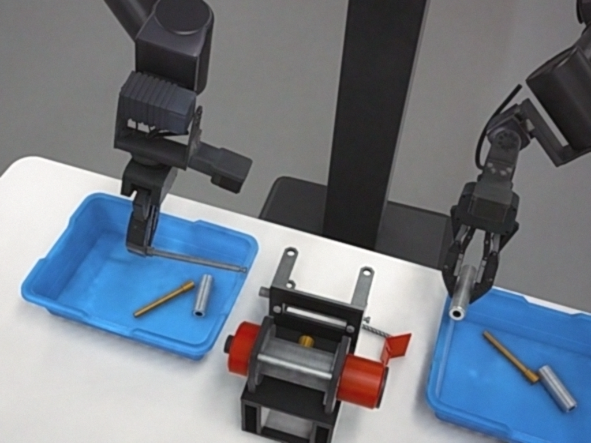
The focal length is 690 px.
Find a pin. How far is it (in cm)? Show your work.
Position in the image: (176, 292)
Edge pixels: (133, 315), (193, 283)
Apparent size = sqrt((193 - 133)^2 + (315 - 283)^2) = 68 px
Real size: about 11.1 cm
Distance = focal length * real size / apparent size = 690 * 11.1 / 68 = 112.6 cm
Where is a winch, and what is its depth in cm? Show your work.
Position in the image: (280, 380)
Edge pixels: (235, 331), (388, 371)
Apparent size = sqrt((388 - 235)^2 + (371 - 331)^2) = 158 px
Real size: about 20.5 cm
Distance = focal length * real size / apparent size = 690 * 20.5 / 158 = 89.5 cm
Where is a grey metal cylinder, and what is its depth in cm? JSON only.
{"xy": [457, 314], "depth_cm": 98.8}
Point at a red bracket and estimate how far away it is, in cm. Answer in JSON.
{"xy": [390, 346], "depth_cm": 104.0}
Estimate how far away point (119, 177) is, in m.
2.364
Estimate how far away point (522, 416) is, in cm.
104.3
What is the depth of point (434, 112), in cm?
267.7
